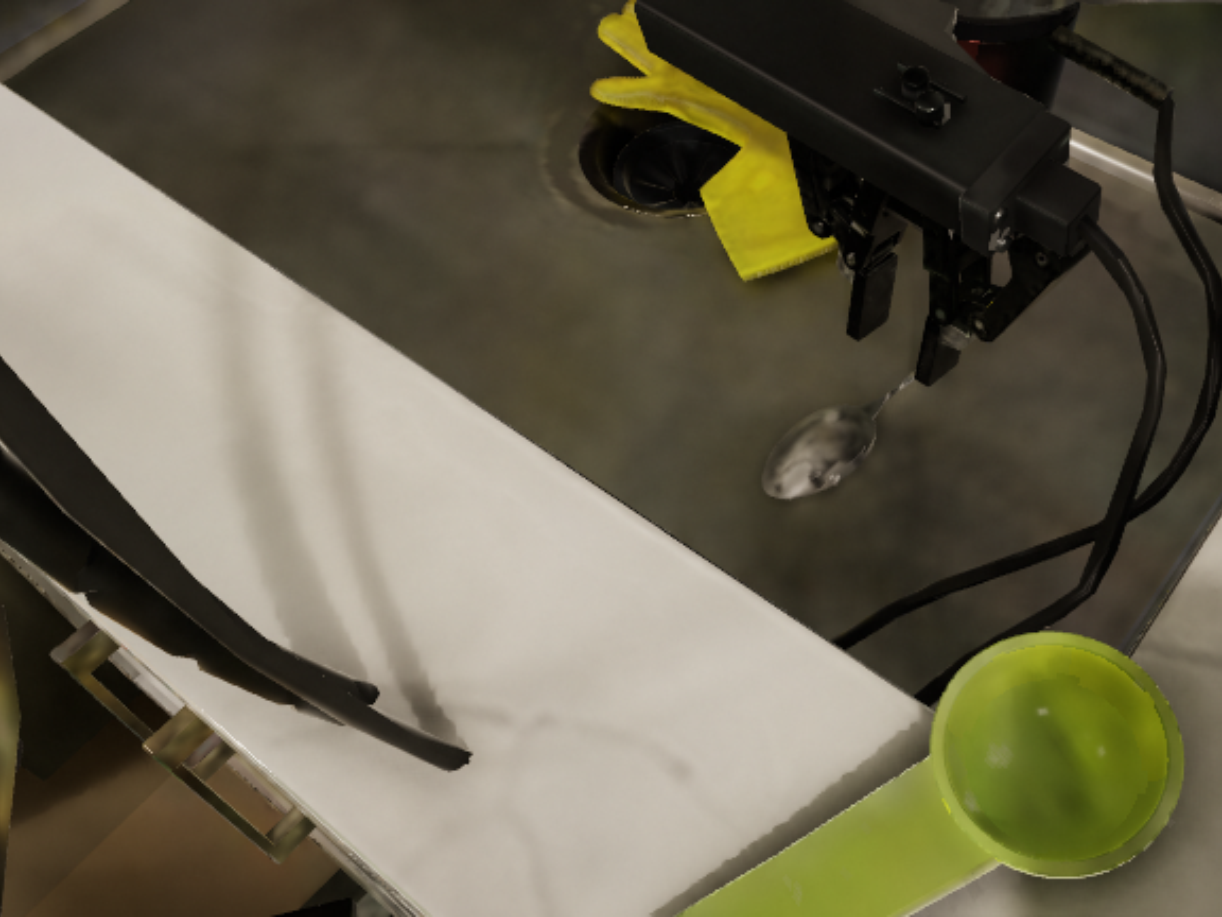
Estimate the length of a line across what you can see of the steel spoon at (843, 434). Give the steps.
Real size ≈ 3.0 cm
Opposite edges: (821, 409), (864, 458)
Size in pixels = √((864 − 821)² + (458 − 409)²) = 65 px
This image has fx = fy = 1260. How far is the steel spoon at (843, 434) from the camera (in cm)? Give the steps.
Distance = focal length × real size ÷ size in pixels = 1260 × 3.0 ÷ 65 = 58.2 cm
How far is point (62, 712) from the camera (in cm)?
119.0
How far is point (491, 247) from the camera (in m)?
0.633
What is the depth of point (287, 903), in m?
1.145
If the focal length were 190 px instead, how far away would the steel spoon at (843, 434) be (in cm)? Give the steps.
Distance = focal length × real size ÷ size in pixels = 190 × 3.0 ÷ 65 = 8.8 cm
